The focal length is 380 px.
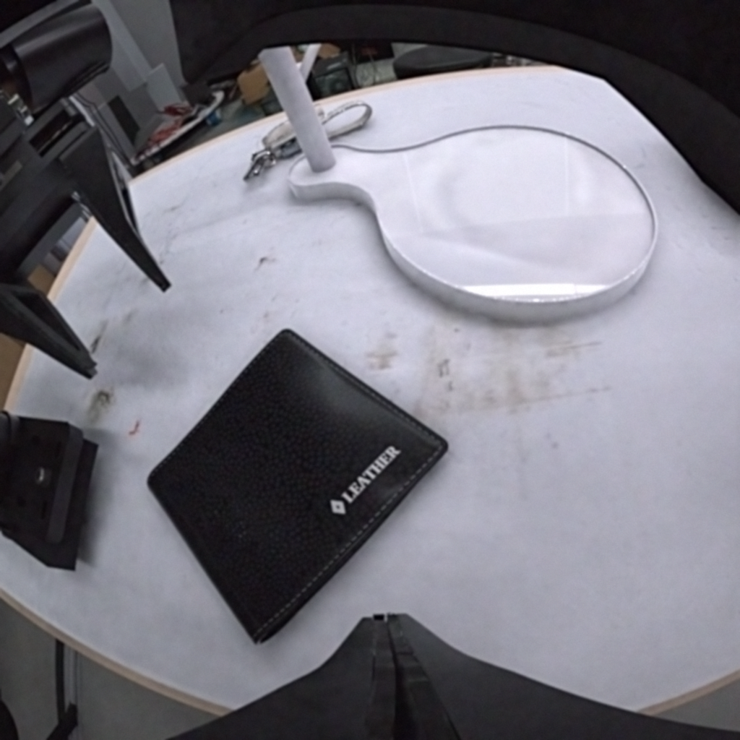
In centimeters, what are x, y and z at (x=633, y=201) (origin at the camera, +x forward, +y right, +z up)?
(17.0, 15.4, 9.9)

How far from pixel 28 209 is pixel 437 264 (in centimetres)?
19.8

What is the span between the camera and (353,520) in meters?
0.131

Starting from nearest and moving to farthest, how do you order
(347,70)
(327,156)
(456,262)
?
(456,262) → (327,156) → (347,70)

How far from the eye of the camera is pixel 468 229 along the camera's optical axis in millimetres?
188

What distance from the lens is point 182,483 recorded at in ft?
0.517

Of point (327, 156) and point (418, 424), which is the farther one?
point (327, 156)

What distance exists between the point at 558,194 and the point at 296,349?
0.559ft

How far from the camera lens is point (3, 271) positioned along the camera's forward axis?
0.123 m

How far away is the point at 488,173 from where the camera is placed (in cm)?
20.6

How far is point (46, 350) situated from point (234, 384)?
0.093m

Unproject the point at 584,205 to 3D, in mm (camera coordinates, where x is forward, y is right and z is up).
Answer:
(177, 121, 93)

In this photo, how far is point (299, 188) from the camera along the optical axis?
0.247 m

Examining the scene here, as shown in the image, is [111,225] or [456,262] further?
[456,262]

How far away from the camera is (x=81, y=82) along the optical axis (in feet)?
0.432

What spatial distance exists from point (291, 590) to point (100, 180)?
0.590 ft

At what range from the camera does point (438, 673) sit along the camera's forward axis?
36mm

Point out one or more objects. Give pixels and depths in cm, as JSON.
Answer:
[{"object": "black leather wallet", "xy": [269, 485], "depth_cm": 14.7}, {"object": "white peg stand", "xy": [527, 196], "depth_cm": 19.0}, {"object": "cream car key case", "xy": [277, 136], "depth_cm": 28.2}]
